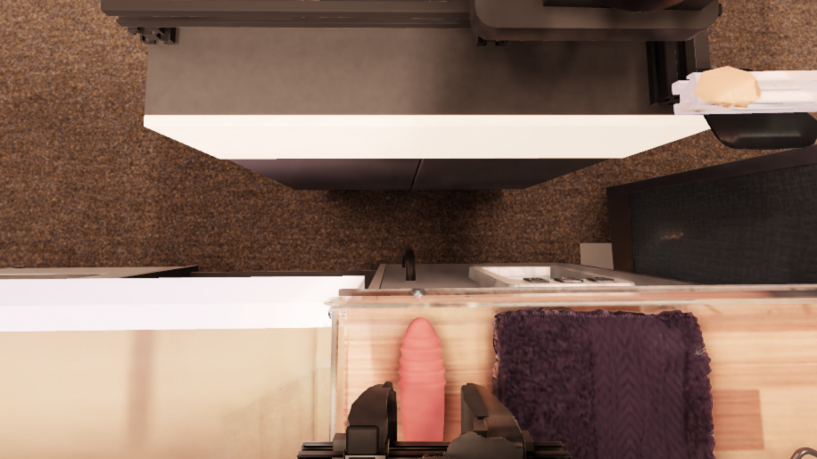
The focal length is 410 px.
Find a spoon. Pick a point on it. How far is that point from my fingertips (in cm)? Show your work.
Where the fingertips would meet: pixel (427, 407), depth ≈ 19.3 cm
Spoon: pixel (419, 368), depth ≈ 20.2 cm
Ahead = object depth - fingertip depth = 20.2 - 19.3 = 0.9 cm
Right of the fingertips ≈ -0.3 cm
Down from the fingertips ≈ -1.4 cm
Straight-line distance = sqrt(ahead^2 + right^2 + down^2) = sqrt(0.9^2 + (-0.3)^2 + (-1.4)^2) = 1.7 cm
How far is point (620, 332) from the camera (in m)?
0.208
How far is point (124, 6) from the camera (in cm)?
23.0
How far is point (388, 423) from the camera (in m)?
0.158
